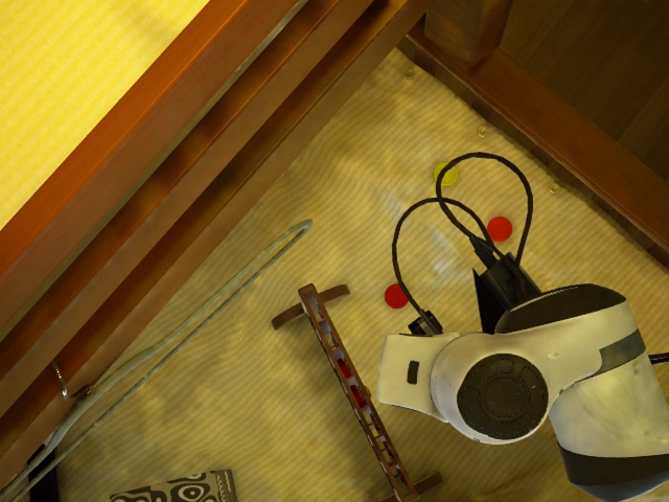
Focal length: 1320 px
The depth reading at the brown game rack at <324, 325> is 59.0 inches.
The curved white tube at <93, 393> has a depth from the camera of 41.0 inches.
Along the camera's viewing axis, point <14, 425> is 38.4 inches out.
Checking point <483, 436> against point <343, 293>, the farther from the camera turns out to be point <343, 293>.
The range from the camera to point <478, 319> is 65.6 inches.
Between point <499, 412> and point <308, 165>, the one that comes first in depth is point <499, 412>.
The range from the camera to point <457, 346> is 44.2 inches.
